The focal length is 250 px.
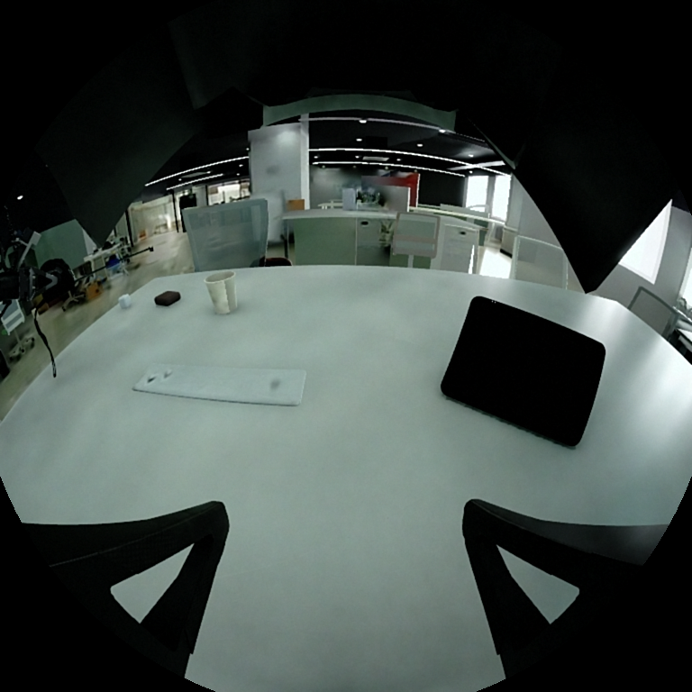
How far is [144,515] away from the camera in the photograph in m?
0.162

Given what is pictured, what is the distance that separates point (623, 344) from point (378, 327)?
78.6 cm

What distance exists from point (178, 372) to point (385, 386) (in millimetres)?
326

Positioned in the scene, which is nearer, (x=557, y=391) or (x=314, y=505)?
(x=314, y=505)

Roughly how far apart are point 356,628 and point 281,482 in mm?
158

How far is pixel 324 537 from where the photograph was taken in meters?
0.178

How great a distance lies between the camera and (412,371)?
369mm

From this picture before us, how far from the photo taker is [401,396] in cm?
32.8

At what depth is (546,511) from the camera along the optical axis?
169mm

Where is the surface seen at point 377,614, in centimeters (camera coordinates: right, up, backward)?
(2.5, -20.9, -11.7)

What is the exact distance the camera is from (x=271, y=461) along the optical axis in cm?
24.2

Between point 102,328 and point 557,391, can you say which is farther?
point 102,328

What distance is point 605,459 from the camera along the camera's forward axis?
196 mm

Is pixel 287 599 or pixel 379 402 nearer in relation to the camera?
pixel 287 599

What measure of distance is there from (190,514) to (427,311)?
54.9cm

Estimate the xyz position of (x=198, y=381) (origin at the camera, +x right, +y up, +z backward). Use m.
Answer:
(-0.222, -0.054, -0.337)

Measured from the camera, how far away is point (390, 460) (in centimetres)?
24.7

